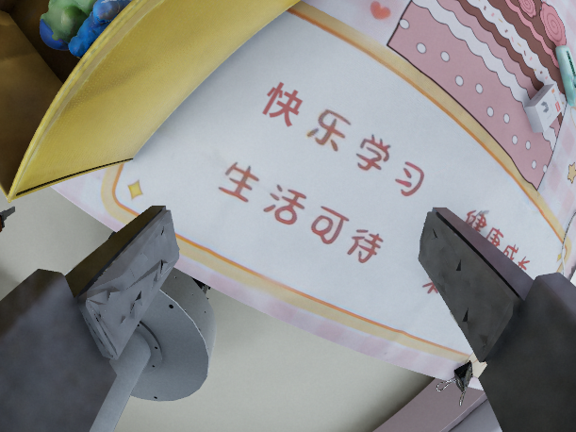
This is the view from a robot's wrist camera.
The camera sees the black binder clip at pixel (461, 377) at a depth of 28 cm.
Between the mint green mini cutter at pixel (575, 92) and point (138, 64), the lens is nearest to point (138, 64).
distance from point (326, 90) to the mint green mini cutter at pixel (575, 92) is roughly 29 cm
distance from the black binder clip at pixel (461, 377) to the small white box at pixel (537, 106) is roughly 33 cm
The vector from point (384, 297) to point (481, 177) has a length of 14 cm.
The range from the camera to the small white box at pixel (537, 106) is 17 cm.
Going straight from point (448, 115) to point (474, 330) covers 20 cm.
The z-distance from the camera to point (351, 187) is 20 cm.
